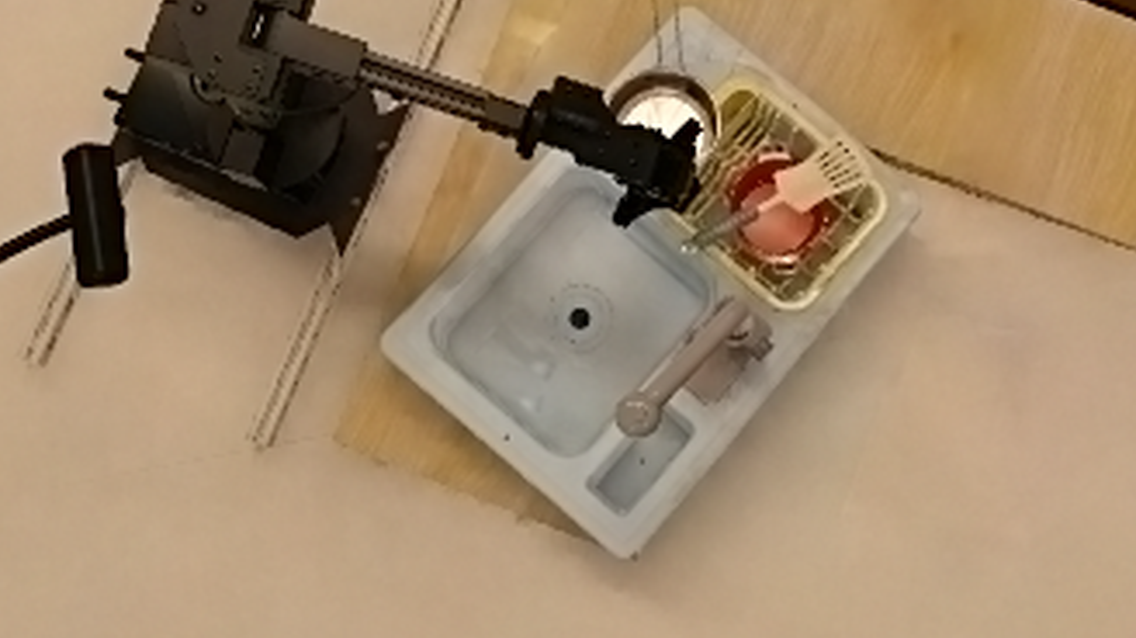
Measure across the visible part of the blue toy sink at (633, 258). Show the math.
Physical size ≈ 27.6 cm
Edge pixels: (531, 169), (778, 384)
Size in pixels = sqrt((778 - 531)^2 + (384 - 169)^2) = 327 px
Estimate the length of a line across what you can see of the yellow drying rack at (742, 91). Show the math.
Physical size ≈ 14.4 cm
Edge pixels: (673, 225), (784, 100)
Size in pixels = sqrt((784 - 673)^2 + (225 - 100)^2) = 167 px
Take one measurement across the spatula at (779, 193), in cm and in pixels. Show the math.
Physical size ≈ 17.6 cm
Edge pixels: (678, 244), (862, 152)
Size in pixels = sqrt((862 - 678)^2 + (244 - 152)^2) = 206 px
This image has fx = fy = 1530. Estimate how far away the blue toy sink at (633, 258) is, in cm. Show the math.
Depth = focal length * physical size / size in pixels = 1530 * 27.6 / 327 = 129.1 cm
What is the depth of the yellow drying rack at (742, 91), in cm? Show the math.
Depth = focal length * physical size / size in pixels = 1530 * 14.4 / 167 = 131.9 cm
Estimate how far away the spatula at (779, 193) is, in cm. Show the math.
Depth = focal length * physical size / size in pixels = 1530 * 17.6 / 206 = 130.7 cm
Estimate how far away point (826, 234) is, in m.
1.351
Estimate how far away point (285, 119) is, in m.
1.281
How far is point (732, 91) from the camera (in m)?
1.311
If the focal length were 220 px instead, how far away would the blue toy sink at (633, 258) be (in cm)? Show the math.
Depth = focal length * physical size / size in pixels = 220 * 27.6 / 327 = 18.6 cm
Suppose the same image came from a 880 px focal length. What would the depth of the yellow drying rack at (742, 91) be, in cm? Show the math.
Depth = focal length * physical size / size in pixels = 880 * 14.4 / 167 = 75.9 cm
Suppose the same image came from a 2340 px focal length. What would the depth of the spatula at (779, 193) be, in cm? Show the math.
Depth = focal length * physical size / size in pixels = 2340 * 17.6 / 206 = 199.9 cm
